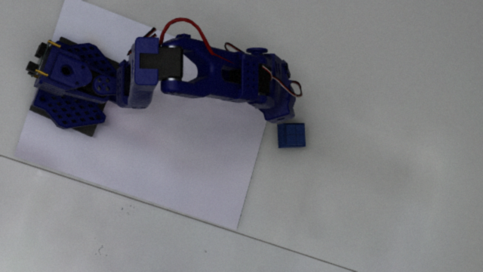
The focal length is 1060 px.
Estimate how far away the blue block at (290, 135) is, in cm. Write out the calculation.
True span ≈ 3.6 cm
Endpoints: (277, 135), (304, 135)
Span in pixels = 304 - 277 = 27 px
Depth = focal length × true span / span in pixels = 1060 × 3.6 / 27 = 141.3 cm
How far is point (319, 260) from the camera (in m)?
1.40
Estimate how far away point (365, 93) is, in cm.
144.0
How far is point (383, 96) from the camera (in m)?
1.45
